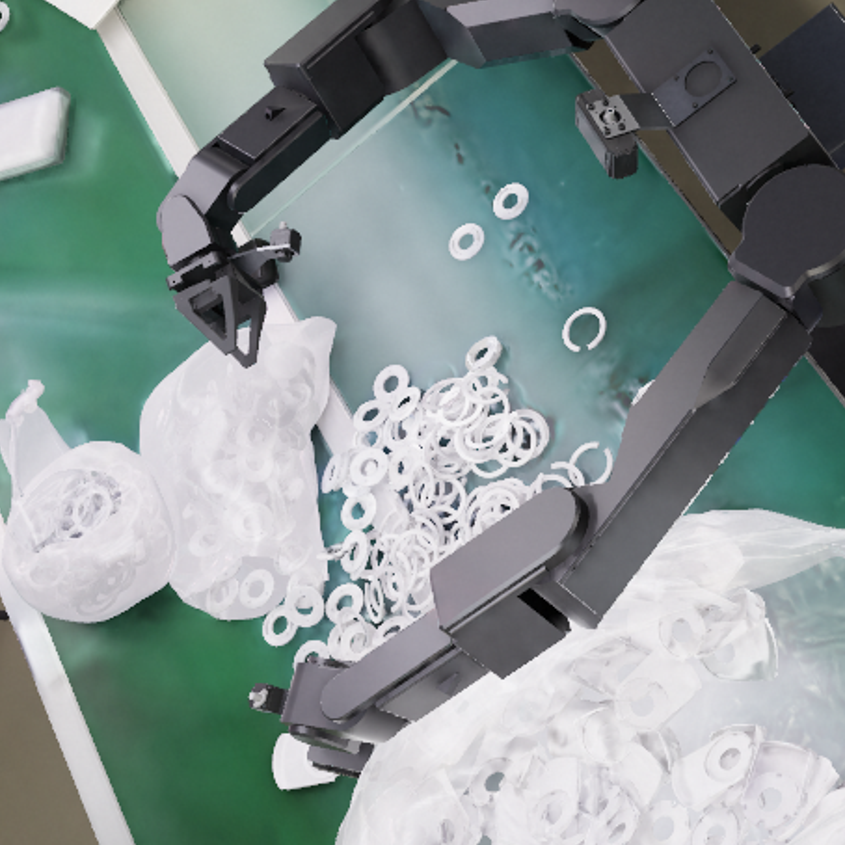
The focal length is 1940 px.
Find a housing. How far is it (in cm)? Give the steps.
Position in the image: (691, 784)
Edges: (675, 792), (753, 747)
Span in the image = √((753 - 675)² + (792 - 747)²) = 90 px
True span ≈ 8.6 cm
Depth = focal length · true span / span in the image = 1940 · 8.6 / 90 = 185.4 cm
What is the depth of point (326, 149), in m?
2.406
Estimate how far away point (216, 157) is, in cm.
212.5
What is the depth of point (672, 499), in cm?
174.4
